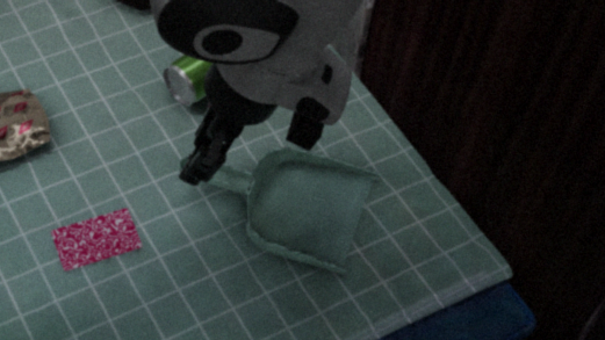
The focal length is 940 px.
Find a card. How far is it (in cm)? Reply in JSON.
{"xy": [99, 244], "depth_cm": 100.4}
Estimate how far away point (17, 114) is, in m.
1.069
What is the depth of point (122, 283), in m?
0.979
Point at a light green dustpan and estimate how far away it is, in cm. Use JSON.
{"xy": [330, 201], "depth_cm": 105.3}
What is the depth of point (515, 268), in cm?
146.0
